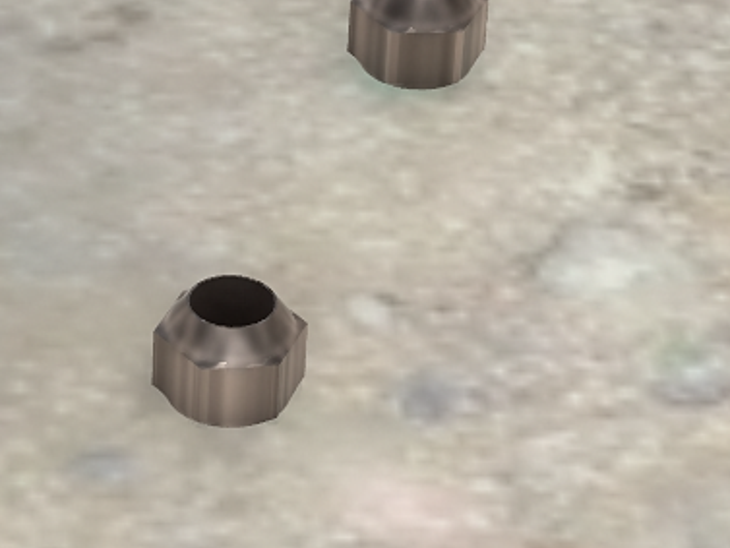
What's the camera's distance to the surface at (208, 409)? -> 65.3cm
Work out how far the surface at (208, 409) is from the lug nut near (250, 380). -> 0.8cm
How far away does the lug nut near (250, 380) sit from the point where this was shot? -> 65.2cm
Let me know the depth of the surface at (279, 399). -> 65.6cm
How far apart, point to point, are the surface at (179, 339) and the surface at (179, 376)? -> 0.6cm
